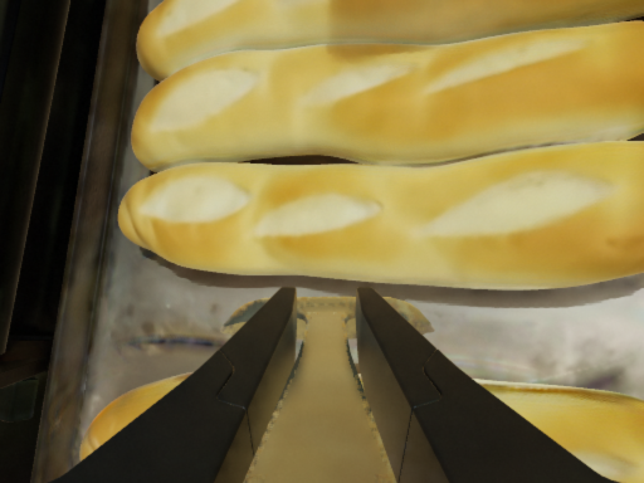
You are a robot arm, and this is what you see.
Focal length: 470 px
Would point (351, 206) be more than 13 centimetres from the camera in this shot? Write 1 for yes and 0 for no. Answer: 1
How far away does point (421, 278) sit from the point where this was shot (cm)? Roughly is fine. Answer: 26
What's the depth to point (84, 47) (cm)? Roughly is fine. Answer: 44
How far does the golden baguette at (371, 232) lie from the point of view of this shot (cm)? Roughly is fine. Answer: 26
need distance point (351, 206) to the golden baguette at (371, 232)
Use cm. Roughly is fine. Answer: 2
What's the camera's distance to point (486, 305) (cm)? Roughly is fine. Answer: 28
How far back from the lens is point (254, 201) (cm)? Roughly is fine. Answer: 29
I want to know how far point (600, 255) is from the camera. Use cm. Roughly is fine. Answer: 21
